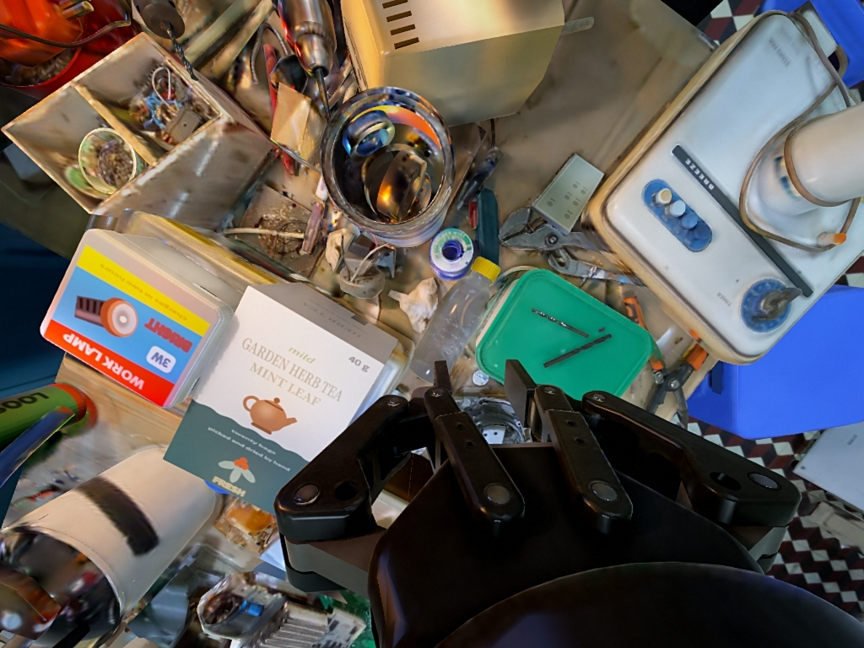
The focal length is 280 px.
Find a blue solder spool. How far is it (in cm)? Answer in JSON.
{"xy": [448, 237], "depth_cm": 31.5}
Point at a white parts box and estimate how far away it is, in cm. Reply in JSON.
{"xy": [229, 161], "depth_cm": 28.3}
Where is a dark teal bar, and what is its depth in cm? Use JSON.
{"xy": [488, 210], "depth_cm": 33.1}
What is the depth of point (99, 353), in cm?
18.5
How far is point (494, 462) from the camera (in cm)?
7.5
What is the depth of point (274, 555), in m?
0.295
